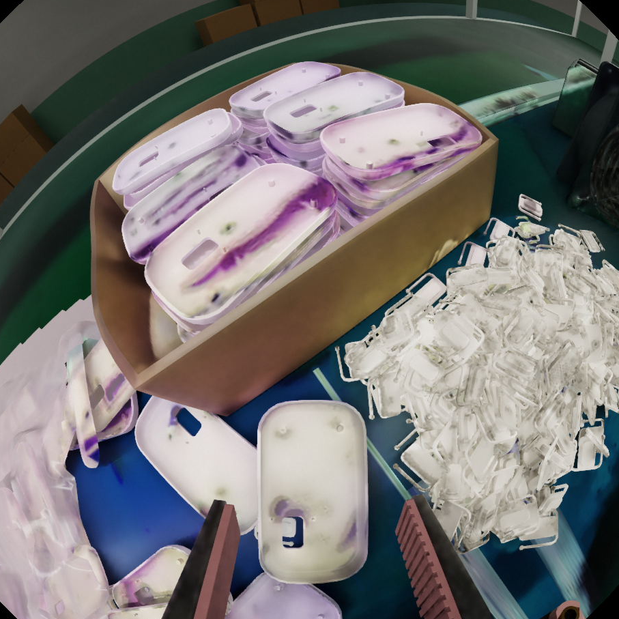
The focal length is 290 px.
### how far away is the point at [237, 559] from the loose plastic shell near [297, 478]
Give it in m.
I get 0.061 m.

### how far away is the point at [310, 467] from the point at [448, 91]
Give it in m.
I get 0.360 m.

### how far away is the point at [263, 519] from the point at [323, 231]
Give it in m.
I get 0.129 m.

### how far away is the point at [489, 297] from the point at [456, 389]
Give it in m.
I get 0.051 m.

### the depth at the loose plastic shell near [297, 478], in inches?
Depth: 4.4 in.

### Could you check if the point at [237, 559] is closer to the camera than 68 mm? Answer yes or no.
No

